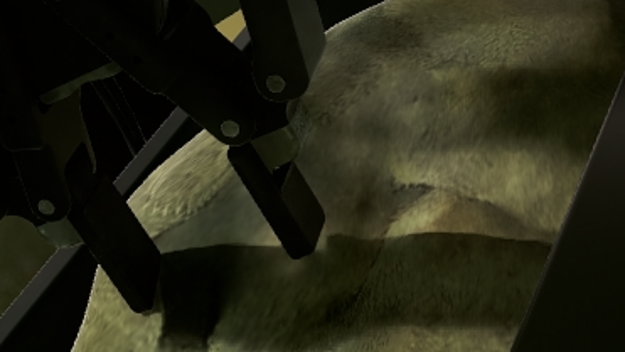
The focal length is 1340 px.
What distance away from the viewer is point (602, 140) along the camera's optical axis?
214mm

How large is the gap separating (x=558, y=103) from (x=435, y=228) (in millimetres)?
61

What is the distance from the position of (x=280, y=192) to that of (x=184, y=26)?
5.1cm

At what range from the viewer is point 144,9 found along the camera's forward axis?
0.337 m

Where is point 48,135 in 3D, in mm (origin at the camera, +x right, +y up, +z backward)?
(-72, 11, -360)

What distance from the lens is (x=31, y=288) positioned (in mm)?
451

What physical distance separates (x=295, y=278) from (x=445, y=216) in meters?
0.046

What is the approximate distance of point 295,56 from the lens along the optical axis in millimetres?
330

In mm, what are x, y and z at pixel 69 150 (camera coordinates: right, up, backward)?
(-68, 7, -374)

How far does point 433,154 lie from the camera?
1.333 ft

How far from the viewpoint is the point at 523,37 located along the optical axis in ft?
1.419

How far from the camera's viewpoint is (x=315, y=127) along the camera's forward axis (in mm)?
420

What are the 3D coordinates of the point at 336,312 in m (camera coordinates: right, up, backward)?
(0.006, -0.036, -0.356)

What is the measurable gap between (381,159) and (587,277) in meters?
0.227

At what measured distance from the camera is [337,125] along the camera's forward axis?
42.0 centimetres

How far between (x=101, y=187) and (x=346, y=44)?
0.115 metres

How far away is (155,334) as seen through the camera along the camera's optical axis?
0.376m
